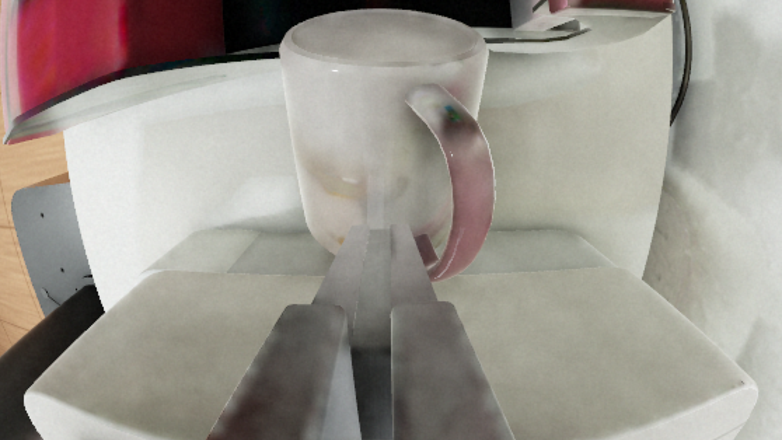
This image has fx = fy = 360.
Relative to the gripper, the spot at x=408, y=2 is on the right.
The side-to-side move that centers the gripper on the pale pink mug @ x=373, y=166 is 3 millimetres left.
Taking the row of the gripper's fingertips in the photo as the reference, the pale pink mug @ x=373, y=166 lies above it.
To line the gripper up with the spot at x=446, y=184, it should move 25 millimetres right and 9 millimetres up.
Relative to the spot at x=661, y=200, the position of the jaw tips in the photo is lower.
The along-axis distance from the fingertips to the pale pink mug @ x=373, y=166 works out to 42 millimetres.
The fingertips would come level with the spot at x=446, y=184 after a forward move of 59 millimetres.
